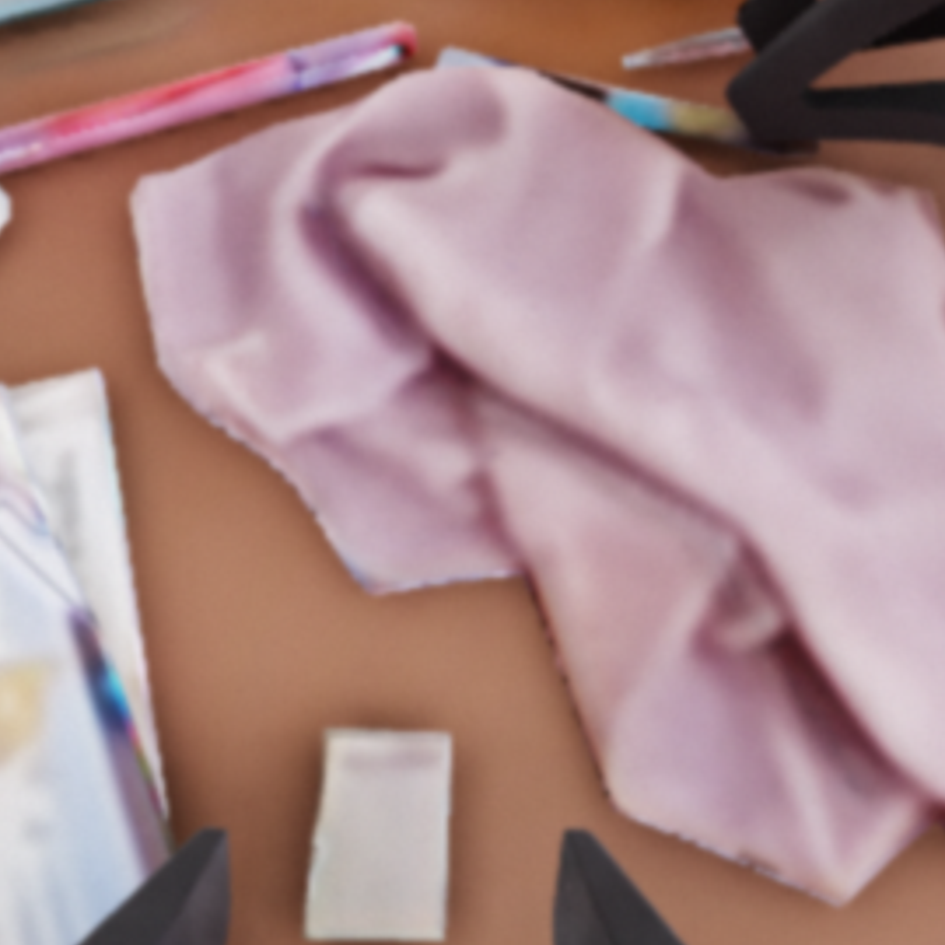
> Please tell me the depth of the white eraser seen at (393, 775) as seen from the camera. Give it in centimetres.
14.6
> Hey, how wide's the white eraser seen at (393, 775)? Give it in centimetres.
2.1
